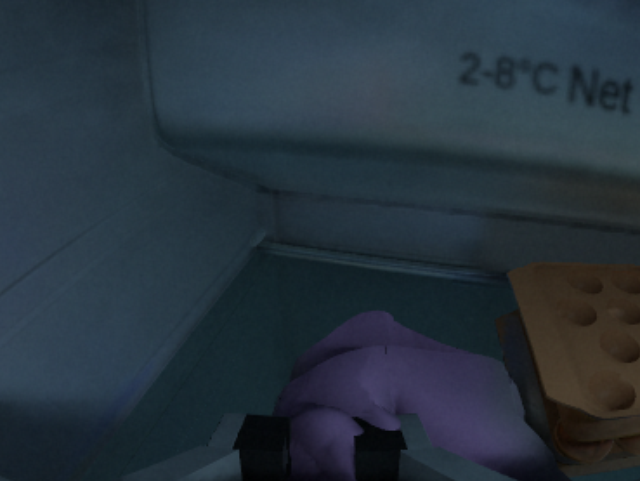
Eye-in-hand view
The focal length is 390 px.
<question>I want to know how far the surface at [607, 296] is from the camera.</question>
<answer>172 mm.</answer>
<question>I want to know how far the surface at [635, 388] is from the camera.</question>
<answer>118 mm.</answer>
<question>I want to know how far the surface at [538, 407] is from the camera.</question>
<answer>154 mm.</answer>
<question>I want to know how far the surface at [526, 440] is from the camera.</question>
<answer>73 mm.</answer>
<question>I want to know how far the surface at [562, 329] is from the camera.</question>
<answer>156 mm.</answer>
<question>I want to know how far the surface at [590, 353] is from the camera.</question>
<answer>140 mm.</answer>
